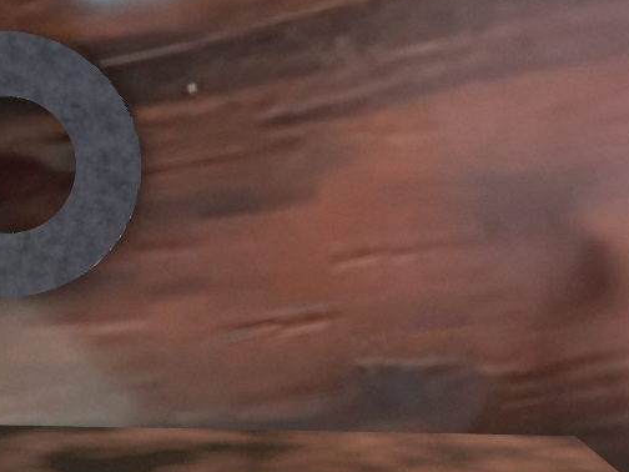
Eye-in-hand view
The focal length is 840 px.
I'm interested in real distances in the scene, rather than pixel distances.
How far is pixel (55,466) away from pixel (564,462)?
5.0 cm.
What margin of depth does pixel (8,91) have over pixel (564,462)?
7.7 cm.
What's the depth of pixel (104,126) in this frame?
16.4 cm.
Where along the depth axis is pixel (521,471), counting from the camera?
8.2 cm.
